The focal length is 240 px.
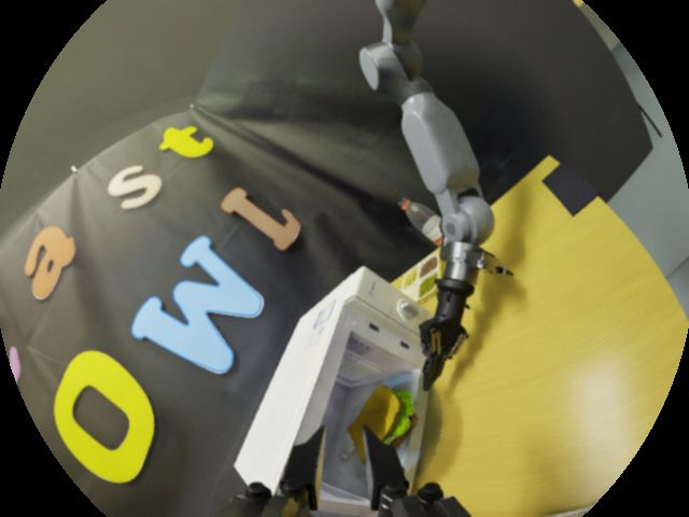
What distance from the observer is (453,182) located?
356 millimetres

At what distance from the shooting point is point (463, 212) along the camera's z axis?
1.197 ft

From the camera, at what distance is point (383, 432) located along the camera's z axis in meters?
0.330

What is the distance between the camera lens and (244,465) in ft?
0.989

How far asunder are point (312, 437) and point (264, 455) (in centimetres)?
29.3

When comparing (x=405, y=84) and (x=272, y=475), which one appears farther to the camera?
(x=405, y=84)

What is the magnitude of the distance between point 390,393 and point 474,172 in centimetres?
42.0

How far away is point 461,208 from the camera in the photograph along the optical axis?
0.367 metres

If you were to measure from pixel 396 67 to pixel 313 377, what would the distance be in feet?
1.748

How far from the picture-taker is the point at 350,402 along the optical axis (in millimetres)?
554

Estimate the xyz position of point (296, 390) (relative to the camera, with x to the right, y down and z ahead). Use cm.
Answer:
(-7.6, 21.0, 34.2)

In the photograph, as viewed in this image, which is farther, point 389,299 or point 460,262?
point 389,299

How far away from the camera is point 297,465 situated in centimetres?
7.5

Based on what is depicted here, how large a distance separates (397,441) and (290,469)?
1.149 ft

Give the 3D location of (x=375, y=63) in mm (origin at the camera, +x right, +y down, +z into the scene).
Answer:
(55, -351, 334)

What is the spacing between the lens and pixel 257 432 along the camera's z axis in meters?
0.360
